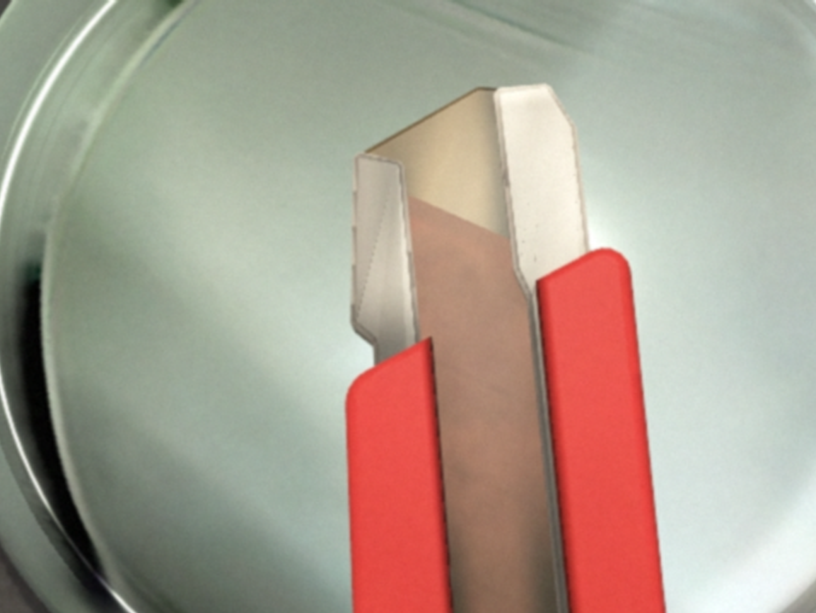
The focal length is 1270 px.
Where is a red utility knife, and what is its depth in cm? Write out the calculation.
Pixel: (495, 574)
Opposite edges: (346, 420), (645, 409)
Size in the image = sqrt((645 - 346)**2 + (420 - 409)**2) = 299 px
Physical size ~ 2.7 cm
Distance from the camera = focal length * physical size / size in the image = 1270 * 2.7 / 299 = 11.5 cm
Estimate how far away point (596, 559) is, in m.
0.112
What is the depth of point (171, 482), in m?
0.188
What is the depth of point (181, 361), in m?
0.192
